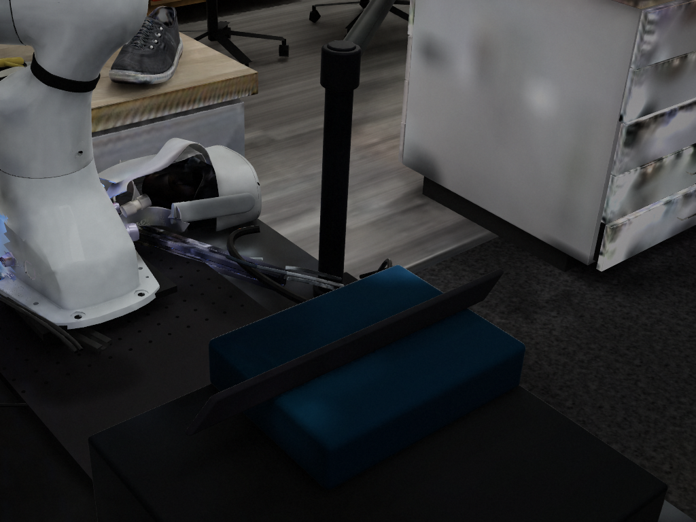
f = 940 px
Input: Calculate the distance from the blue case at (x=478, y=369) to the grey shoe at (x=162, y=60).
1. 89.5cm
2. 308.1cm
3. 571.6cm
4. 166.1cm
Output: 1.
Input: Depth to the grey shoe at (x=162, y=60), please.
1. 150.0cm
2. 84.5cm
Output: 1.
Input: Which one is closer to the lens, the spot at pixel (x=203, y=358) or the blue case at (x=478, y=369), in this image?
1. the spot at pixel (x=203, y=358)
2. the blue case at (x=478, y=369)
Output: 2.
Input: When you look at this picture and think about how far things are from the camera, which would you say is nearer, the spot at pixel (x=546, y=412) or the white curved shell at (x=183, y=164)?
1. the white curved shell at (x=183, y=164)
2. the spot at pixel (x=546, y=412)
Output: 2.
